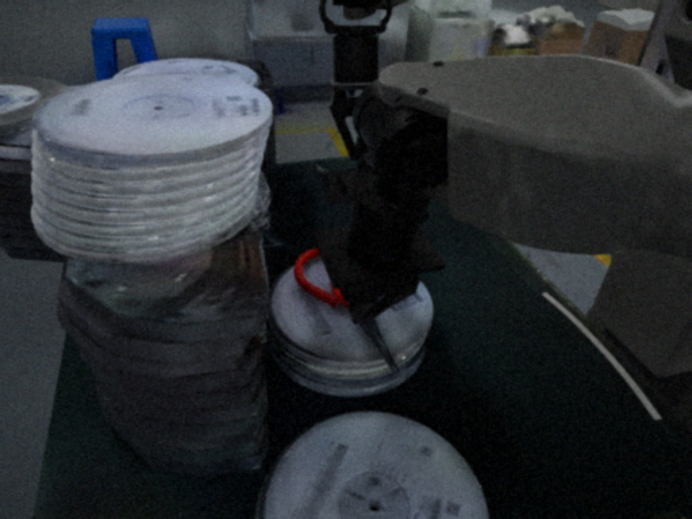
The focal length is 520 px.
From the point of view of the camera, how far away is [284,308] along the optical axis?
1.782 ft

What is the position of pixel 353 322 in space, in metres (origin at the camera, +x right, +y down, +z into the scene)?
(0.007, 0.063, 0.520)

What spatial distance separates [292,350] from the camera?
20.04 inches

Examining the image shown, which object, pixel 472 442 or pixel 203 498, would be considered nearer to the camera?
pixel 203 498

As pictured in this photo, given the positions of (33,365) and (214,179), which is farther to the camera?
(33,365)

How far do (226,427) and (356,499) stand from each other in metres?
0.116

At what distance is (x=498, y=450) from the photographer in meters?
0.474

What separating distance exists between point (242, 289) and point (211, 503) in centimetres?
19.1

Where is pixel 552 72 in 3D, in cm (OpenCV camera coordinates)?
(12.3, -11.2, 31.2)

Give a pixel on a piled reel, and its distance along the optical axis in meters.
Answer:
(188, 237), 0.390 meters

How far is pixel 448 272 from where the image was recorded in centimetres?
68.6

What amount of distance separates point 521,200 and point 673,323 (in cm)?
59.2

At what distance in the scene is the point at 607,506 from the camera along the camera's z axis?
43.5cm

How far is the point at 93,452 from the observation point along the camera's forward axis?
45.7cm

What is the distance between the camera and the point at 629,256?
2.689 ft

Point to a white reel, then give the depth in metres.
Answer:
(316, 339), 0.509 metres

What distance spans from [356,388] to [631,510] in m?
0.253

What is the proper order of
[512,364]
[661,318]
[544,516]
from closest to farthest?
1. [544,516]
2. [512,364]
3. [661,318]

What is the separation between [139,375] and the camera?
14.52 inches
